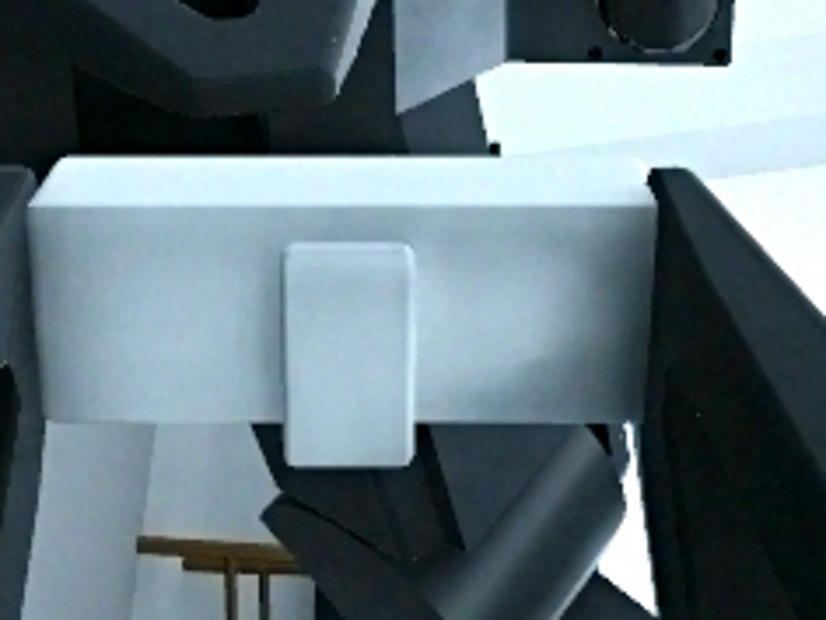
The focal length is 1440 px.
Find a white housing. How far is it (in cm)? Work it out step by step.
Location: (344, 299)
Edges: (31, 311), (651, 311)
Size in pixels = 651 − 31 = 620 px
Real size ≈ 4.7 cm
Distance = focal length × real size ÷ size in pixels = 1440 × 4.7 ÷ 620 = 10.9 cm
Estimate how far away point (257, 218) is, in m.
0.106
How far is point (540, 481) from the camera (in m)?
0.481
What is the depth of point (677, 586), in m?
0.102
